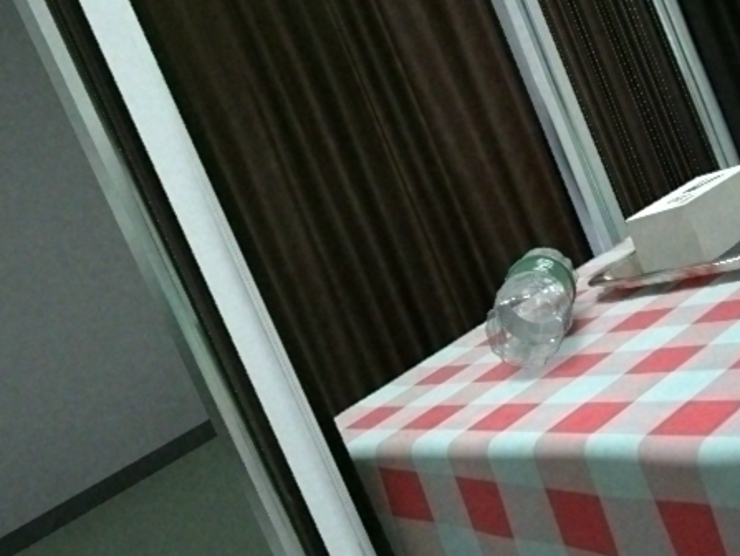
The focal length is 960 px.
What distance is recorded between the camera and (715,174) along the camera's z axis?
34.68 inches

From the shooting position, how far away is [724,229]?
32.32 inches

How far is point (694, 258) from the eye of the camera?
806 millimetres

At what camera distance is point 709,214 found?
0.812 meters

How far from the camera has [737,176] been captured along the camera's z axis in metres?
0.844

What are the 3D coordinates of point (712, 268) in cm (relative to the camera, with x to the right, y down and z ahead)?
(27.2, -0.7, 76.1)

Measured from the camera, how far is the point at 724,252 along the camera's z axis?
821 mm

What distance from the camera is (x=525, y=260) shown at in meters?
0.828

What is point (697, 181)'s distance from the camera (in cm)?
88.7
